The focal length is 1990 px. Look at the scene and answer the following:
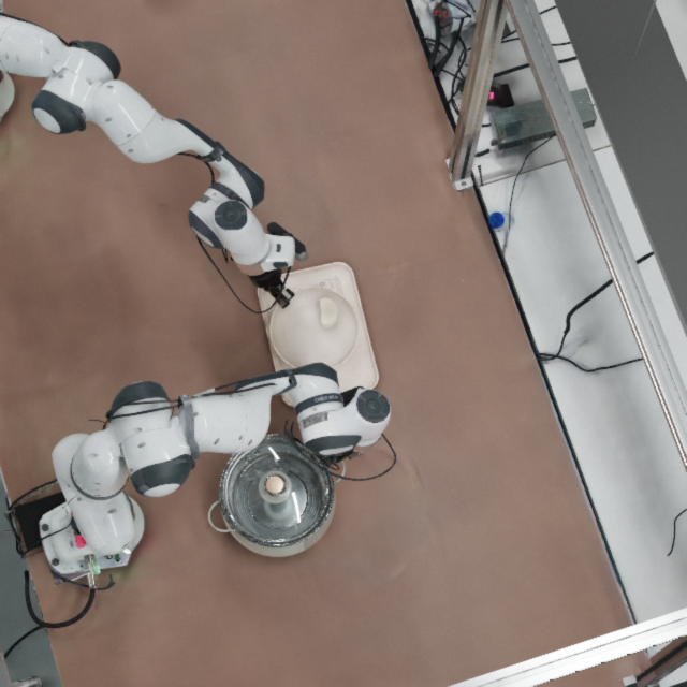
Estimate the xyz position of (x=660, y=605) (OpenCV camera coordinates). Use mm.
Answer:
(685, 567, 4290)

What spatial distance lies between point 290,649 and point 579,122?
4.824ft

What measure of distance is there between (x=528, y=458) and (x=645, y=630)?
1.276m

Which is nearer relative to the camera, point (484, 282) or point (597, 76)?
point (597, 76)

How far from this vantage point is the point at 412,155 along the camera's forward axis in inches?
179.11

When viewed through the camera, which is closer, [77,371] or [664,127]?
[664,127]

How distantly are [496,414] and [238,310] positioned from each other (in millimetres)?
620

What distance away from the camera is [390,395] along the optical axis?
440.0 centimetres

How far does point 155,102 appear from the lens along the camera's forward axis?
4.578 metres

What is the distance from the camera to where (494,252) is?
4.487 metres

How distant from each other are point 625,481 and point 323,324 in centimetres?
74.6

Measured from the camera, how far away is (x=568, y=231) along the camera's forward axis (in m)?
4.513

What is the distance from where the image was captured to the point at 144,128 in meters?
4.060

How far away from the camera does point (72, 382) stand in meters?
4.404

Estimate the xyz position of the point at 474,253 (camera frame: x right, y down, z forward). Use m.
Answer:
(0.297, -0.202, 4.488)

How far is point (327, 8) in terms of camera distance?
4.644 m

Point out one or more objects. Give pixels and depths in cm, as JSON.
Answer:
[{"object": "light green pot", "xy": [251, 542], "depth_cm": 419.8}]
